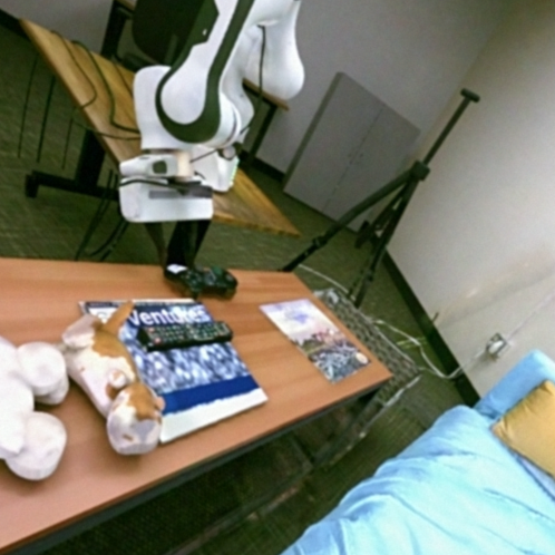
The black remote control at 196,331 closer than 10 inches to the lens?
no
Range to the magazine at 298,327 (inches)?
around 35.0 inches
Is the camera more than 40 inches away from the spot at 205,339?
no
